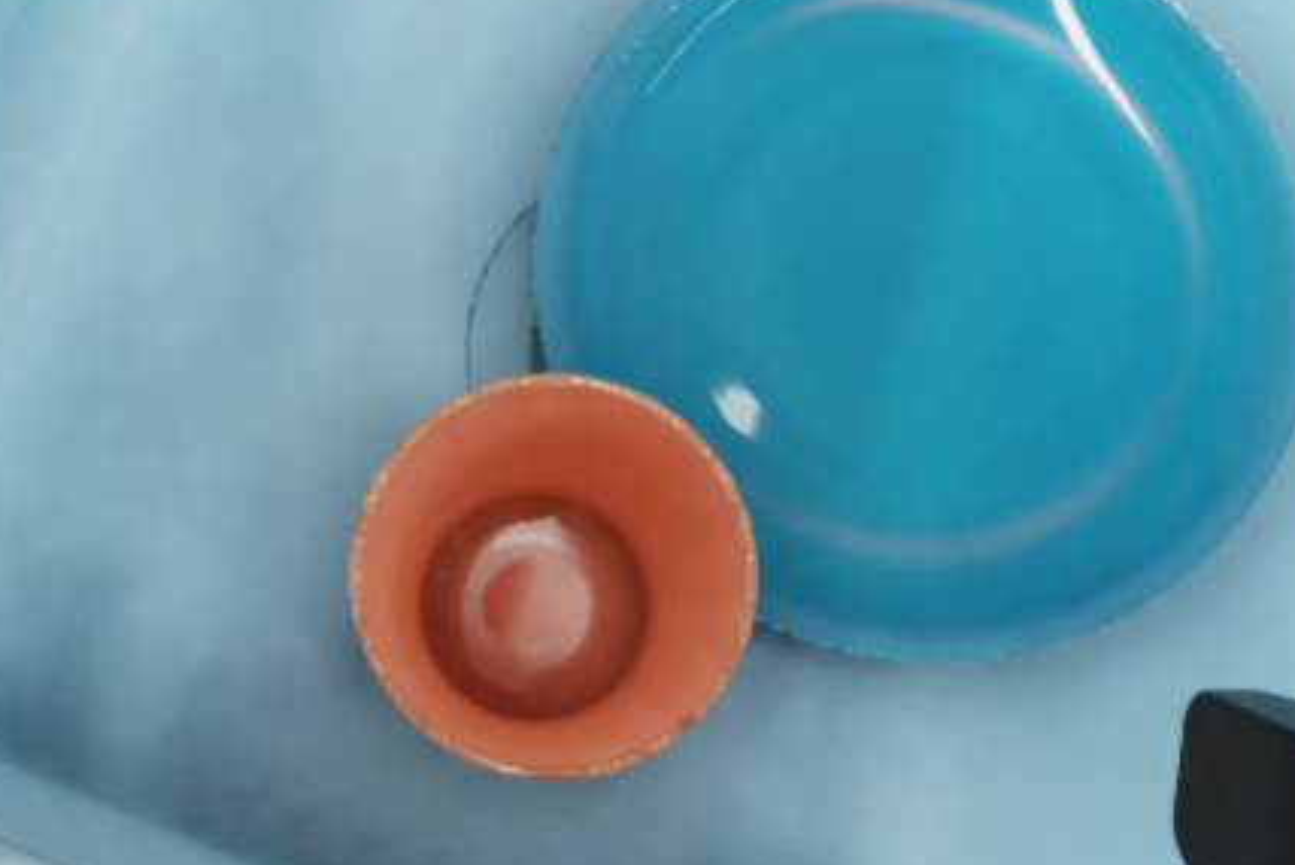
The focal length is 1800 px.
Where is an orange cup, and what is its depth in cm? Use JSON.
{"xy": [550, 605], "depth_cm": 23.0}
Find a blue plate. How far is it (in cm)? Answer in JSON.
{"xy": [908, 359], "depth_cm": 23.2}
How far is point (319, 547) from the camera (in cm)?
23.3
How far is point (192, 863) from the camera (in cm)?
20.2
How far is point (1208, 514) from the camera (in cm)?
22.5
